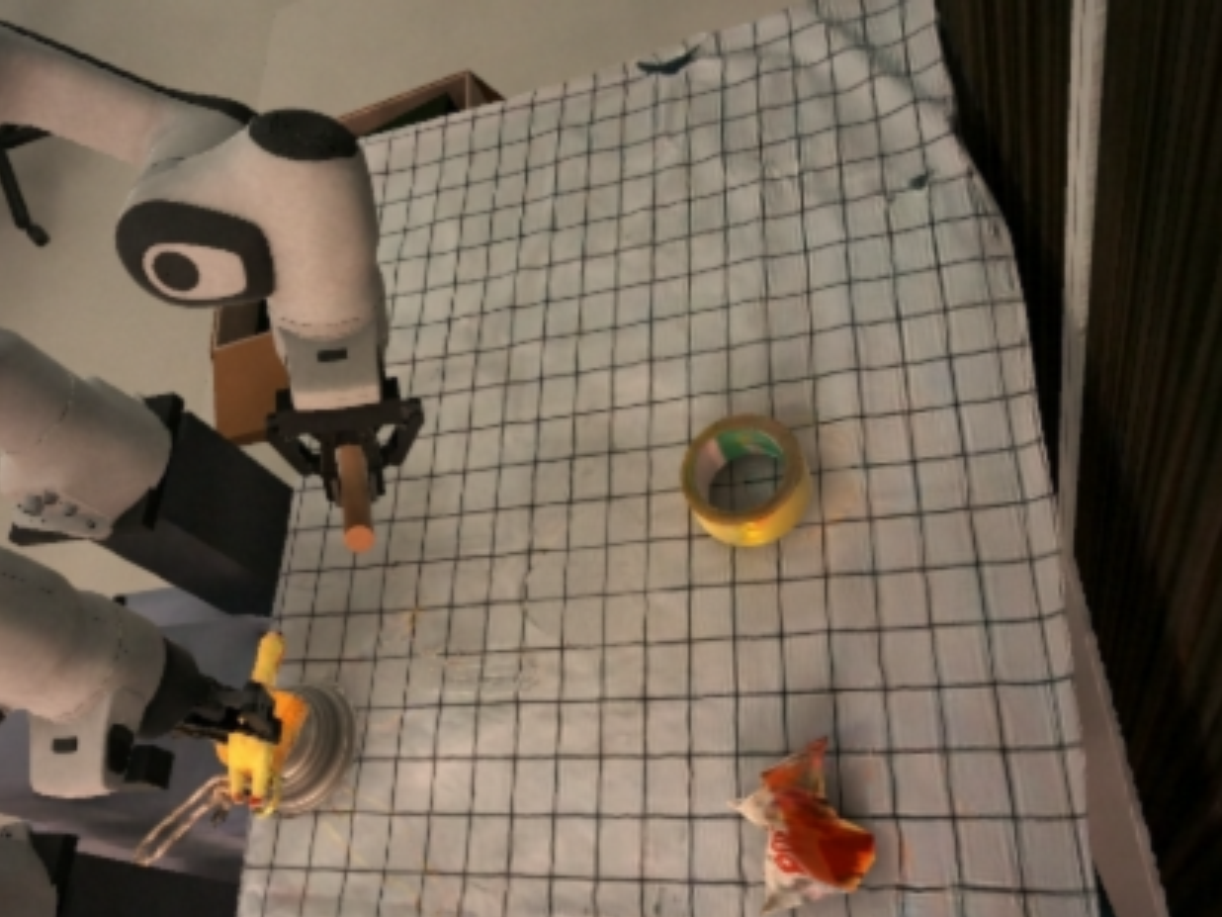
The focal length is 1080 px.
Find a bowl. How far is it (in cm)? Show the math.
Pixel: (330, 716)
Endpoints: (314, 809), (320, 683)
Apparent span = √((320 - 314)² + (809 - 683)²) = 126 px
Real span ≈ 11.4 cm
Distance from the camera = focal length × real span / apparent span = 1080 × 11.4 / 126 = 97.7 cm
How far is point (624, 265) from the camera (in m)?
1.117
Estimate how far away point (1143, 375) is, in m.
0.740
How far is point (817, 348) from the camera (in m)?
0.980
